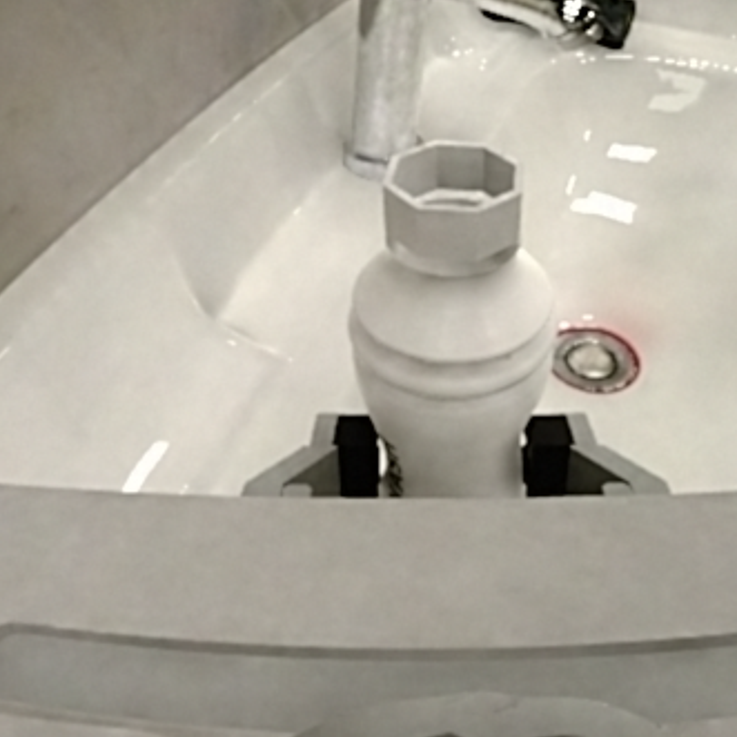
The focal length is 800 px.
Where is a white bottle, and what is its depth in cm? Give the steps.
Pixel: (413, 319)
Edge pixels: (347, 319), (556, 319)
Apparent span = 556 - 347 = 209 px
Physical span ≈ 4.0 cm
Distance from the camera = focal length · physical span / apparent span = 800 · 4.0 / 209 = 15.3 cm
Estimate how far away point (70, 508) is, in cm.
13.1
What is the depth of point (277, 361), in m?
0.369
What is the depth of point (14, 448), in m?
0.270
